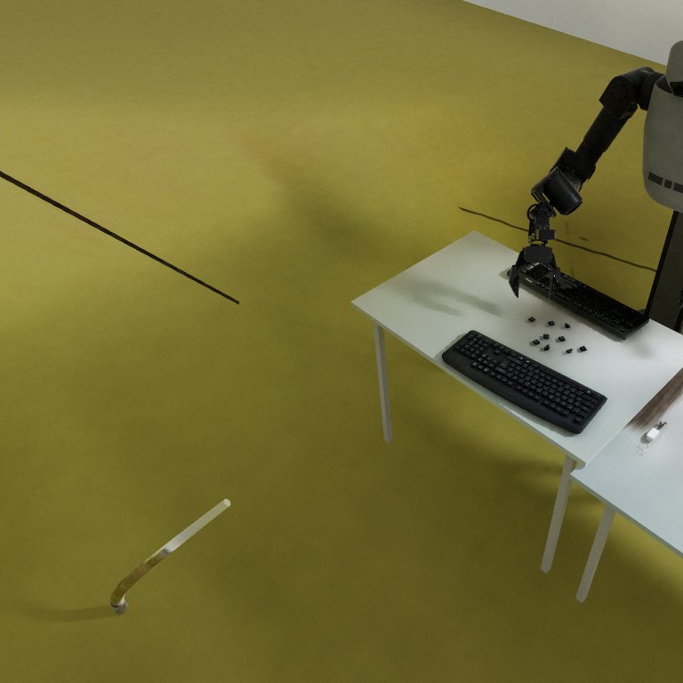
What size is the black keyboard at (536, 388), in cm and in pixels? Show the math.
Real size ≈ 44.8 cm
Opposite edges: (451, 345), (594, 417)
Apparent size = √((594 - 451)² + (417 - 345)²) = 160 px
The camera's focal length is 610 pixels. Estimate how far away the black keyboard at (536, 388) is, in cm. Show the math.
Distance = focal length · real size / apparent size = 610 · 44.8 / 160 = 170.8 cm
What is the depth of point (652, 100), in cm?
167.4
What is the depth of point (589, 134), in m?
1.899
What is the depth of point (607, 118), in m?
1.823
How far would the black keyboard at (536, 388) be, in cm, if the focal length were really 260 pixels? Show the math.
Distance = focal length · real size / apparent size = 260 · 44.8 / 160 = 72.8 cm
